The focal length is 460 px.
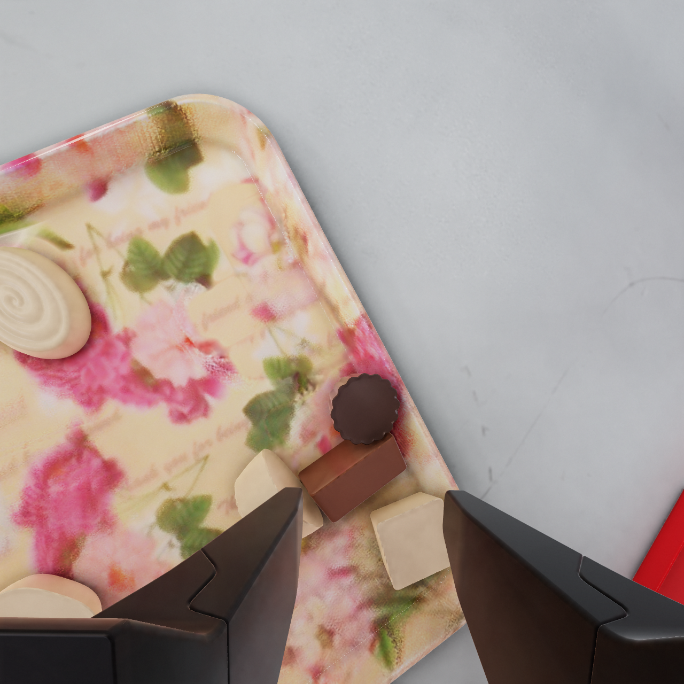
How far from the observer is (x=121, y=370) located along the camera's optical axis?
0.514 feet

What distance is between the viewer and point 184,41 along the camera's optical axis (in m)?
0.166

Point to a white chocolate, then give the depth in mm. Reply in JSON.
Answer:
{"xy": [407, 564], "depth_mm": 170}

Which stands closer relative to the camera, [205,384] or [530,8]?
[205,384]

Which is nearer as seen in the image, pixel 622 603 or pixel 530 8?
pixel 622 603

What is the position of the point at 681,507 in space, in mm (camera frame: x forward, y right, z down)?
(221, 163, 80)

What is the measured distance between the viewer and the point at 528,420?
0.671 feet

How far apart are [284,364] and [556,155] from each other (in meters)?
0.154

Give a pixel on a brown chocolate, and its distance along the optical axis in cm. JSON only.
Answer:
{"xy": [377, 465], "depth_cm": 15.9}

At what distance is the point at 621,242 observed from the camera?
21.7 centimetres

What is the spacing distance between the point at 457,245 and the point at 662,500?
0.163 metres

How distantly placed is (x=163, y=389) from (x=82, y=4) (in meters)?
0.134

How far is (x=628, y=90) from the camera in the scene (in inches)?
8.54

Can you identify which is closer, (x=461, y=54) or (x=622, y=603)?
(x=622, y=603)

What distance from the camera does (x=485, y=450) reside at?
19.9cm

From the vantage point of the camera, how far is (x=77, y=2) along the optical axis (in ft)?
0.514

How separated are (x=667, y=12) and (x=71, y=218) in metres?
0.283

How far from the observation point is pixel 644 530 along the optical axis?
22.2 cm

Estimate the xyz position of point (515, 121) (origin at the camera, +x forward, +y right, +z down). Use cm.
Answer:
(20.1, 7.6, -9.6)
